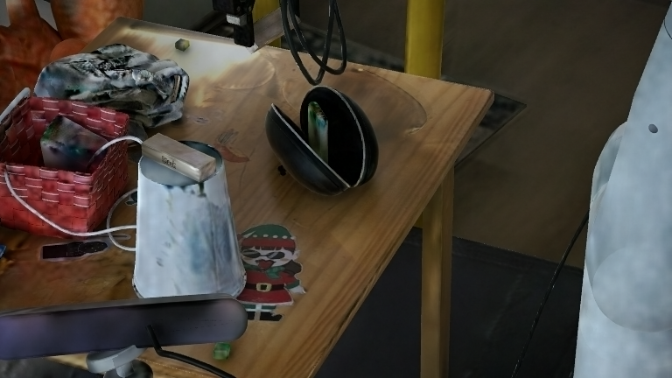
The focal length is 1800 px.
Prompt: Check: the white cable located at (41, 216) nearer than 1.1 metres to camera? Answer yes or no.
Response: no

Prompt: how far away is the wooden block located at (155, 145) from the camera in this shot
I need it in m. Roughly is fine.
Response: 1.7 metres

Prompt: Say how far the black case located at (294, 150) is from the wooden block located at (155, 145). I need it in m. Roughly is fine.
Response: 0.2 metres

